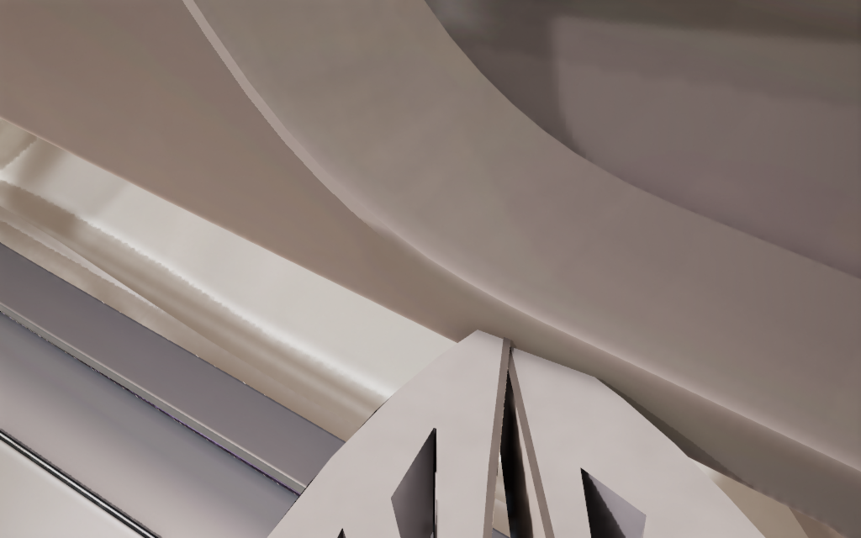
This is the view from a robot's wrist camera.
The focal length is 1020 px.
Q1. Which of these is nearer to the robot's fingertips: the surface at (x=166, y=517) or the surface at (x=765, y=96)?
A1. surface at (x=765, y=96)

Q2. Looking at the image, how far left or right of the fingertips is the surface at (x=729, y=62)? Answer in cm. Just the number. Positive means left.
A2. -3.6

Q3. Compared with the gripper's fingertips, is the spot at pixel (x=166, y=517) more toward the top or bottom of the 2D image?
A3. bottom

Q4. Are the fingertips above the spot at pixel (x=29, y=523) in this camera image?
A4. yes

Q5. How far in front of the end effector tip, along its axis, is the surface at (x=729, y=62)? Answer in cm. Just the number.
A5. 6.2

